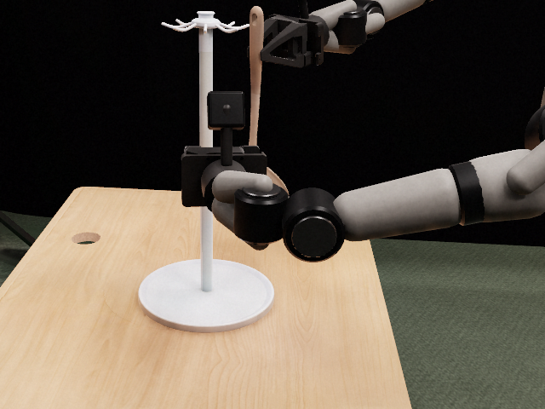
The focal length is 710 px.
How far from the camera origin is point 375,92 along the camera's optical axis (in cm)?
218.9

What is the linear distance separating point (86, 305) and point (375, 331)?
43.2cm

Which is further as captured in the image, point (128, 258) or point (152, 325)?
point (128, 258)

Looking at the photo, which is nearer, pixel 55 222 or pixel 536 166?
pixel 536 166

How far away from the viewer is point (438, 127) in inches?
88.05

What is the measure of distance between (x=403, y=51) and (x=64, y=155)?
1125mm

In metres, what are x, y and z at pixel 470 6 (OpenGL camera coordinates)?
(0.581, 0.581, -2.085)

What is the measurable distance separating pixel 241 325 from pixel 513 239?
5.225 feet

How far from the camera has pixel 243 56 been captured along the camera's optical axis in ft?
7.163

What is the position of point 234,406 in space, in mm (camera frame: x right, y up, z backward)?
(-46, -246, -866)

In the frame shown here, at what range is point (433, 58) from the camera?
215.4 centimetres

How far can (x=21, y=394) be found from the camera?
86.6 cm

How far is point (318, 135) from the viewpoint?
2.251 m

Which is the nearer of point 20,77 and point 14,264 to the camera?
point 20,77

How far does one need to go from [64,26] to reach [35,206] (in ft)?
2.052

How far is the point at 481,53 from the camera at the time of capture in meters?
2.125

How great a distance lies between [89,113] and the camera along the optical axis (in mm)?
2259
